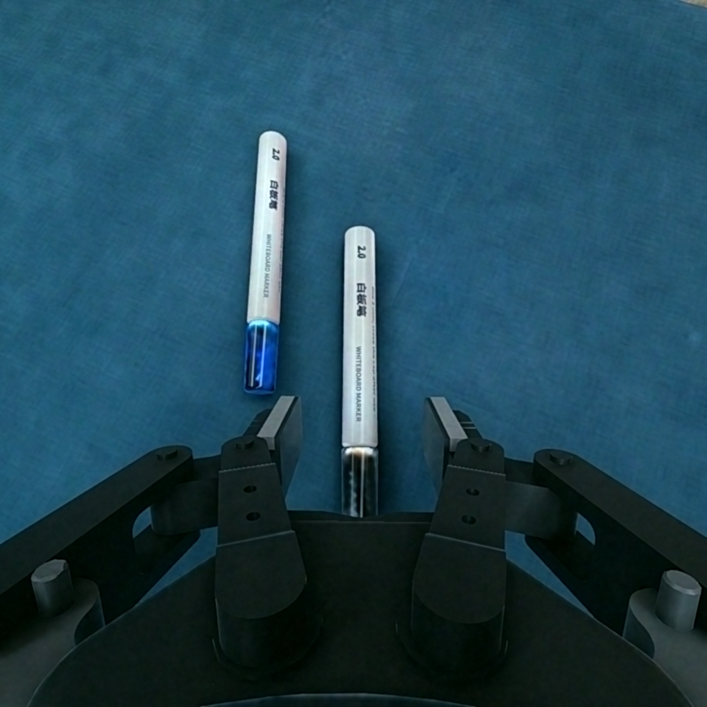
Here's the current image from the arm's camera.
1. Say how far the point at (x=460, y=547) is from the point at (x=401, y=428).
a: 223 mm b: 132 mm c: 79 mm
b
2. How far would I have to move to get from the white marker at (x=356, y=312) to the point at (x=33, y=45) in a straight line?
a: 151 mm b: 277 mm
b
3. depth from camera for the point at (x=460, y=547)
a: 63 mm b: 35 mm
a
